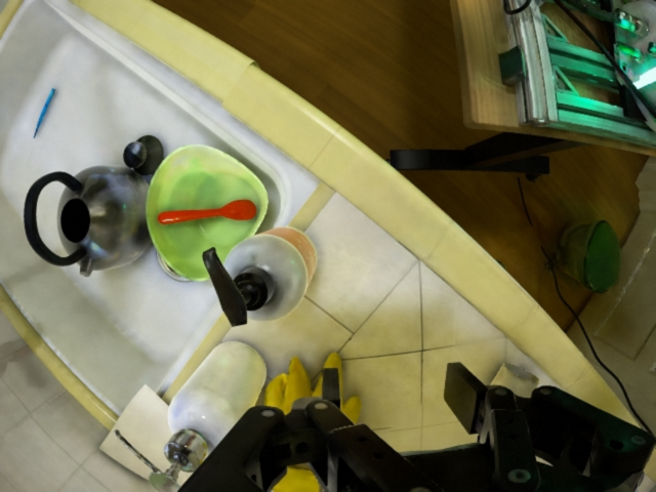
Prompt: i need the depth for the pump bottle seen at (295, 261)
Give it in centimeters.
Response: The pump bottle seen at (295, 261) sits about 23.7 centimeters away.

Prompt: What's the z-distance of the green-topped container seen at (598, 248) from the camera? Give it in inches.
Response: Its depth is about 39.5 inches.

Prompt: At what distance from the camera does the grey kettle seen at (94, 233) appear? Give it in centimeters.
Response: The camera is 42.5 centimeters from the grey kettle seen at (94, 233).

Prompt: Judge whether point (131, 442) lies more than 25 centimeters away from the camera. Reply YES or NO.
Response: YES

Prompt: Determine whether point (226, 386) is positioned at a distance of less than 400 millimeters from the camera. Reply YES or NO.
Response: YES

